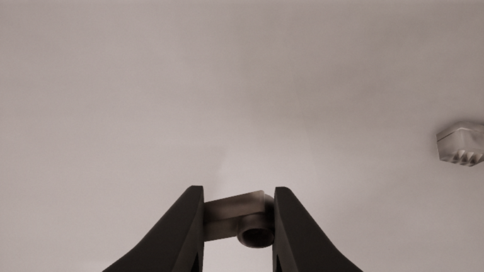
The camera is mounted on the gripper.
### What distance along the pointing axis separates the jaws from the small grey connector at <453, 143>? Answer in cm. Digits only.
2.3

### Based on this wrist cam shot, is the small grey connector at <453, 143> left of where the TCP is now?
no

